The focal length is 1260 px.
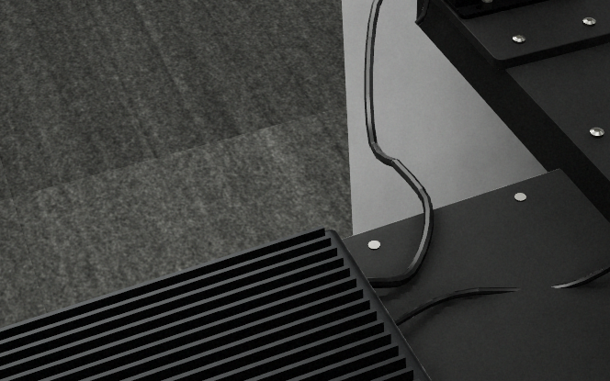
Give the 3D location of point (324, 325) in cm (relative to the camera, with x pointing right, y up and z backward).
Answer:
(0.9, -6.5, -60.3)

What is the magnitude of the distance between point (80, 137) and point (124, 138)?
0.239 feet

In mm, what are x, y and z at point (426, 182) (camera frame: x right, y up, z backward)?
(139, 9, -1430)

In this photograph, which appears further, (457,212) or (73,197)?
(73,197)

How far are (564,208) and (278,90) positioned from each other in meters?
1.39

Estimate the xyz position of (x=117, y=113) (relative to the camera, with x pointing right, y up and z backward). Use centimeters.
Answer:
(-31.0, 12.7, -207.8)

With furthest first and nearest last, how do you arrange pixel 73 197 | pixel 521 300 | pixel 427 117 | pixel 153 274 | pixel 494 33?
1. pixel 73 197
2. pixel 153 274
3. pixel 427 117
4. pixel 494 33
5. pixel 521 300

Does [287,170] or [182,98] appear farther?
[182,98]

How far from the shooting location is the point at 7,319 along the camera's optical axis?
5.704 ft

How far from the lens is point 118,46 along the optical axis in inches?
87.64

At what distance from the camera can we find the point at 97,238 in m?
1.85

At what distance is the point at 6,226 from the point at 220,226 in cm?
32.1

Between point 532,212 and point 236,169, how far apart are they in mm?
1241

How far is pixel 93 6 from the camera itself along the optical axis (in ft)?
7.64

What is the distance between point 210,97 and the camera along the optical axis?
2.10 meters

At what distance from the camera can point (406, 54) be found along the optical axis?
1.30 meters

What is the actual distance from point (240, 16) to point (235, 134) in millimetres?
341

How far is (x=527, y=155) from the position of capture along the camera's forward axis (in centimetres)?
147.1

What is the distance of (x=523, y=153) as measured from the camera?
1.47 m

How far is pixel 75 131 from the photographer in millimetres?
2048

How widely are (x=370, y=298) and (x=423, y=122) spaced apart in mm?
761

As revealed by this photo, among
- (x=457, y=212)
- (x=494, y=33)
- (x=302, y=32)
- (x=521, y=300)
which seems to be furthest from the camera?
(x=302, y=32)
